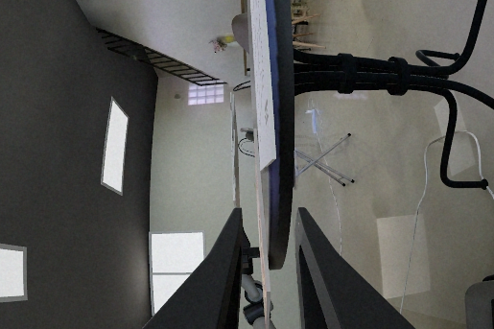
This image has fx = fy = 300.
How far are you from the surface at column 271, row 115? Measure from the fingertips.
approximately 0.060 m
